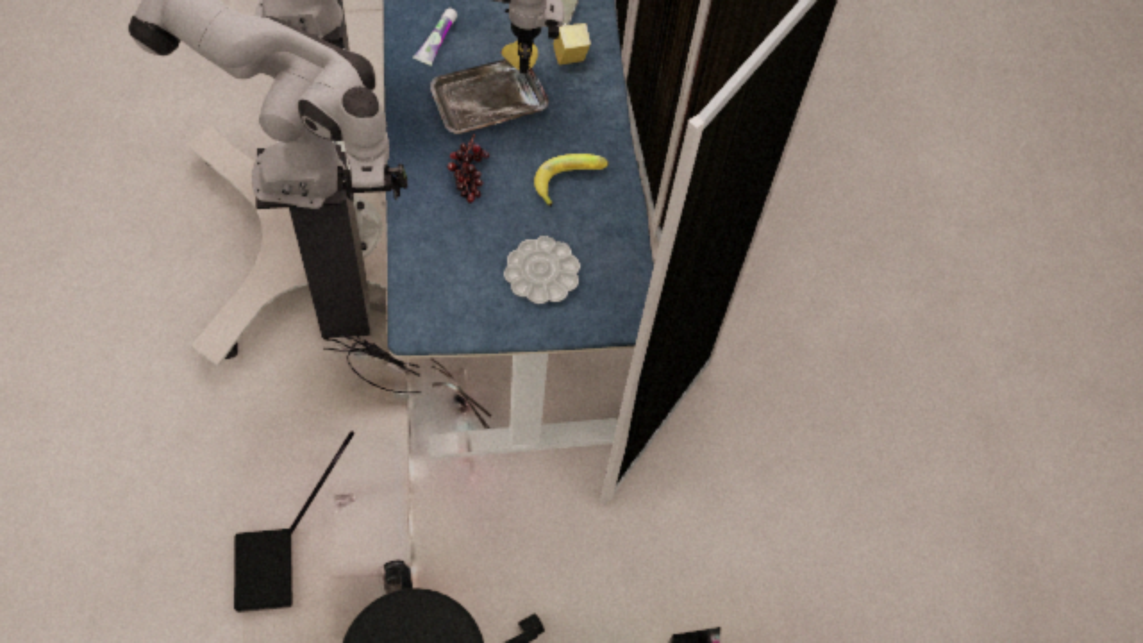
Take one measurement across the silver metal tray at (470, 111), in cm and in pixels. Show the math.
True span ≈ 27.2 cm
Opposite edges: (437, 108), (539, 80)
Span in the image = √((539 − 437)² + (108 − 80)²) = 106 px
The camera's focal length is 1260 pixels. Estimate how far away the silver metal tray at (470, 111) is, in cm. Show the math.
Depth = focal length × true span ÷ span in the image = 1260 × 27.2 ÷ 106 = 323.3 cm
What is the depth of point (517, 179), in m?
3.09
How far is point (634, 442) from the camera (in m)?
3.29
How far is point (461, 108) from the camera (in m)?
3.18
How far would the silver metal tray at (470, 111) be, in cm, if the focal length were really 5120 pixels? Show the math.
Depth = focal length × true span ÷ span in the image = 5120 × 27.2 ÷ 106 = 1313.8 cm
